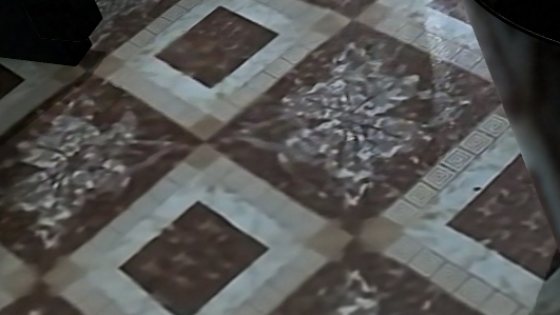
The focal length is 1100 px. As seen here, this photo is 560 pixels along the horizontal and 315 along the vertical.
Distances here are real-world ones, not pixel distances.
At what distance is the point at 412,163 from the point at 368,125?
6.4 cm

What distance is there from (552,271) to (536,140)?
20.0 centimetres

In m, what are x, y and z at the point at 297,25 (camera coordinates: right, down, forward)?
(0.017, -0.129, 1.089)

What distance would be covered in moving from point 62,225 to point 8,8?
26.7 centimetres

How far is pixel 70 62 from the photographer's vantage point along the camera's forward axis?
1.136 metres

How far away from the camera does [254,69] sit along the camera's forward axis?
3.477ft

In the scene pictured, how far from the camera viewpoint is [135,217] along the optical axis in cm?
95.9

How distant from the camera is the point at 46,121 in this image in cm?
108.5

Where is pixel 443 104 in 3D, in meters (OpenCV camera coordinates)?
(0.140, -0.045, 0.961)

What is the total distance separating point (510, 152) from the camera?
2.966ft

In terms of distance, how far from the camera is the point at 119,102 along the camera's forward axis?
3.532ft

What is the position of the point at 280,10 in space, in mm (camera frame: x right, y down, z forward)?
(0, -148, 1114)

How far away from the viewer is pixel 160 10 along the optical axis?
45.98 inches

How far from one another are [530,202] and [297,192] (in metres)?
0.190

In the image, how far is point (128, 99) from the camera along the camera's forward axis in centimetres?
107.7

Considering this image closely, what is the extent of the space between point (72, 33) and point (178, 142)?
178mm

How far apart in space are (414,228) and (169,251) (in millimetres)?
206

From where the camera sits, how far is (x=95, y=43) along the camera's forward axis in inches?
45.52
